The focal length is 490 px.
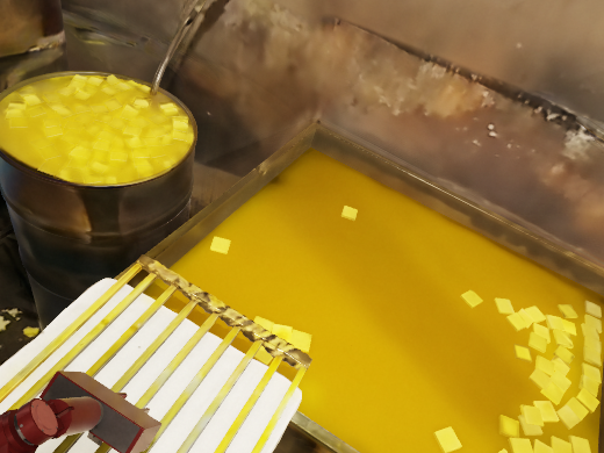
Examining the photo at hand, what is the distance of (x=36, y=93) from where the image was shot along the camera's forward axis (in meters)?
1.458

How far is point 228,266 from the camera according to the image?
1412mm

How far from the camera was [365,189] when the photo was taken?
1805 mm

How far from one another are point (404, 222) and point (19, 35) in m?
1.519

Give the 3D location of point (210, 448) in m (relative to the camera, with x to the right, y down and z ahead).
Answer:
(-0.167, 0.409, 0.895)

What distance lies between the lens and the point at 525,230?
5.594ft

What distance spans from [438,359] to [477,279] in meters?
0.382

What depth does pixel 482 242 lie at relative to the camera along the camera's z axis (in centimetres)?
174.9

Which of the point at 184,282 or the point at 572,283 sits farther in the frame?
the point at 572,283

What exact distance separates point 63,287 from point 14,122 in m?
0.518

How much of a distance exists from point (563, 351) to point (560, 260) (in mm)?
363

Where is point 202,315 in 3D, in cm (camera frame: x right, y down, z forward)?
(-26.1, 23.4, 128.1)

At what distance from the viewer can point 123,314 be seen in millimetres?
1047

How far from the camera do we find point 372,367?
128.6 centimetres

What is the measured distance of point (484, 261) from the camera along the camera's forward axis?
1677 mm

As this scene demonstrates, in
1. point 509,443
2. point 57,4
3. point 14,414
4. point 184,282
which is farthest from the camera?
point 57,4

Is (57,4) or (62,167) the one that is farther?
(57,4)

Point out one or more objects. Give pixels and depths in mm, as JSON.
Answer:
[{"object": "yellow slatted rack", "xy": [218, 310], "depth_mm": 1077}]
